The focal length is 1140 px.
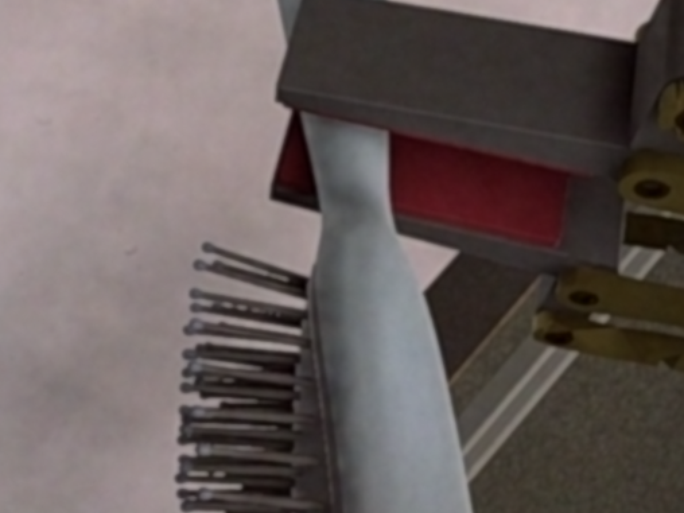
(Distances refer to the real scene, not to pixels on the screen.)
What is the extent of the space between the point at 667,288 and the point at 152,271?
21.5cm

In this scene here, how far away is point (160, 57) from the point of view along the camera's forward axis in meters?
0.367

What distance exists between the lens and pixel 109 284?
386 millimetres

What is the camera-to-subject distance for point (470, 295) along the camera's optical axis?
0.788 m

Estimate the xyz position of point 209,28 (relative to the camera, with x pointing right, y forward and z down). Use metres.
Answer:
(-0.043, 0.372, -0.074)

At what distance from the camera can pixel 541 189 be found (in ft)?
0.731

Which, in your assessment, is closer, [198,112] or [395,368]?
[395,368]

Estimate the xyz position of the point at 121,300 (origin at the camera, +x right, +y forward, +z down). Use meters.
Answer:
(-0.075, 0.390, 0.015)

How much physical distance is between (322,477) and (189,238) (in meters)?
0.249

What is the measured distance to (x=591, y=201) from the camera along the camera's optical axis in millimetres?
226

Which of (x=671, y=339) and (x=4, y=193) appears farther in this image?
(x=4, y=193)

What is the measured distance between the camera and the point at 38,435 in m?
0.392

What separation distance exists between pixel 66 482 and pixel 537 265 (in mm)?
238

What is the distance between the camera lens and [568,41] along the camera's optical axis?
19.7 cm

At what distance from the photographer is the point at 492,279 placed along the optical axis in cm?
79.3

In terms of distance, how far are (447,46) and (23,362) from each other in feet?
0.763

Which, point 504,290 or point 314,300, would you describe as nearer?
point 314,300
